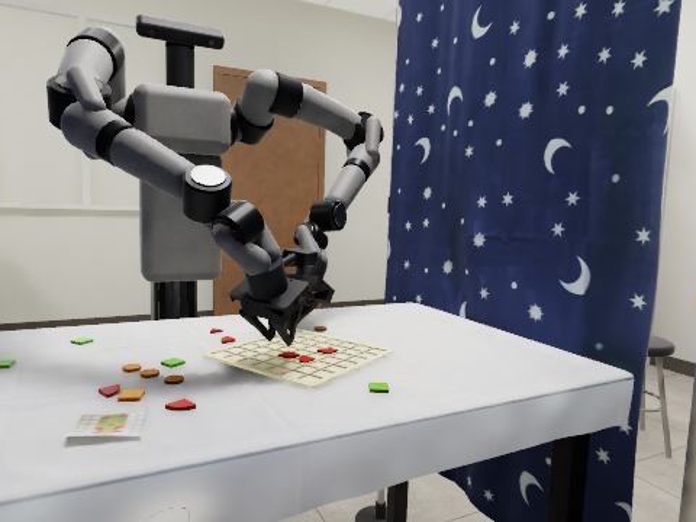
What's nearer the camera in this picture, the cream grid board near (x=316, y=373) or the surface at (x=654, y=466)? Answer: The cream grid board near (x=316, y=373).
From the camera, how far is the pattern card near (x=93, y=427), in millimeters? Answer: ~508 mm.
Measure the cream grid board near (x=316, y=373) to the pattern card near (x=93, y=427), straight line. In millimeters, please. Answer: ~292 mm.
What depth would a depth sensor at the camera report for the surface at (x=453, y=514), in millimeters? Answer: ~1603 mm.
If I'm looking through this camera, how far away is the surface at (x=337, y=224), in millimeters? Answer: ~989 mm.
